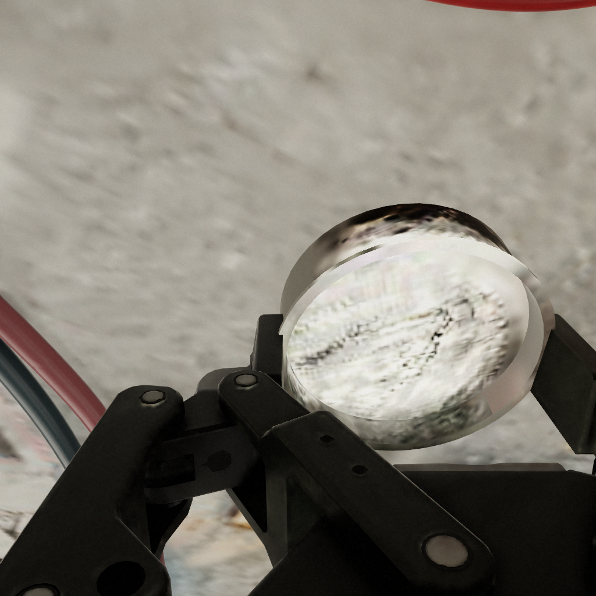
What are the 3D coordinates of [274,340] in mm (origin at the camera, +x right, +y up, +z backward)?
(-6, -11, -142)

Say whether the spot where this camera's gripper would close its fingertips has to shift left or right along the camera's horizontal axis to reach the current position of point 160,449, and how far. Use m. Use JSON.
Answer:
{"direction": "left", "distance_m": 0.057}

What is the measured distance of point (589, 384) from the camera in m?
0.128

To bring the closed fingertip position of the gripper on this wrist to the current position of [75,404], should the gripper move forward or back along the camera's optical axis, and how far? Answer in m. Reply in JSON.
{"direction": "forward", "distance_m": 0.135}

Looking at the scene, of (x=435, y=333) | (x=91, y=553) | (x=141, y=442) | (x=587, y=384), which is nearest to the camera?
(x=91, y=553)

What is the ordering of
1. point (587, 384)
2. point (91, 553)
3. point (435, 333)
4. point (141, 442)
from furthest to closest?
point (435, 333) > point (587, 384) > point (141, 442) > point (91, 553)

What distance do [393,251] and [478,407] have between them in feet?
0.220

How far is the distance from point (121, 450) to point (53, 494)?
0.013m

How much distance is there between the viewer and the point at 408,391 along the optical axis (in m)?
0.169

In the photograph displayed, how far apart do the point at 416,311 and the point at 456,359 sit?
22mm

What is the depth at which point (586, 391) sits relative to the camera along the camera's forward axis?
129 millimetres

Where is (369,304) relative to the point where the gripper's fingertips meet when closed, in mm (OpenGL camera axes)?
(-12, 9, 22)

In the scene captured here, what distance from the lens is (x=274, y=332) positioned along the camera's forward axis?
146 millimetres

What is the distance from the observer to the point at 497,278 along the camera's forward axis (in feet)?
0.486

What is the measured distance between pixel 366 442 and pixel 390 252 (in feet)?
0.218

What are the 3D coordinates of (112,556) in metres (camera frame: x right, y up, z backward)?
(-0.024, -0.034, -0.075)

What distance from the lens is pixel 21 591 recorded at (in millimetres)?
70

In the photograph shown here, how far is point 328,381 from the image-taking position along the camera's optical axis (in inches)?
6.56

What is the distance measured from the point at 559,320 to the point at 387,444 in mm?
60

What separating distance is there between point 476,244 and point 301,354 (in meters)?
0.057

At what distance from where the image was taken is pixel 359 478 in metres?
0.083

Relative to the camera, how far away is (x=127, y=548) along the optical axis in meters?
0.076

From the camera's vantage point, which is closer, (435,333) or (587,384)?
(587,384)

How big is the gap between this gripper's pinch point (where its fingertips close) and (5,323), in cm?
20.1

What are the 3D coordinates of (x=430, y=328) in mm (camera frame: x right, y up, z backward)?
(35, -8, -153)

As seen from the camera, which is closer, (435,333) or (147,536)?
(147,536)

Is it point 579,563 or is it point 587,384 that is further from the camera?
point 587,384
